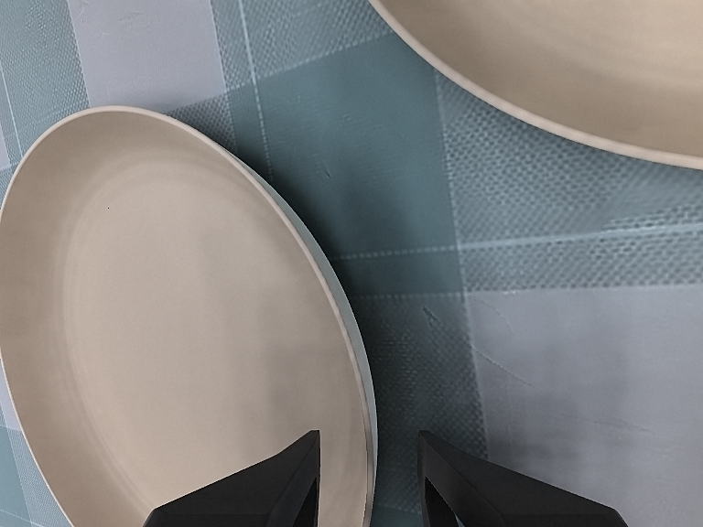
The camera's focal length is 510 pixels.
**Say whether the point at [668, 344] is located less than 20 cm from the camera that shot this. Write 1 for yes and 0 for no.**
1

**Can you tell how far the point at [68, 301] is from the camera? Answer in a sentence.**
The point at [68, 301] sits 24.3 cm from the camera.

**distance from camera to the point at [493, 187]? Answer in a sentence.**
The distance from the camera to the point at [493, 187] comes out to 13.5 cm.

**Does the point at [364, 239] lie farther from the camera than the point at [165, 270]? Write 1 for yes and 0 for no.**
0

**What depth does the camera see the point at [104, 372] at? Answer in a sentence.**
In this image, the depth of the point at [104, 372] is roughly 24.0 cm.

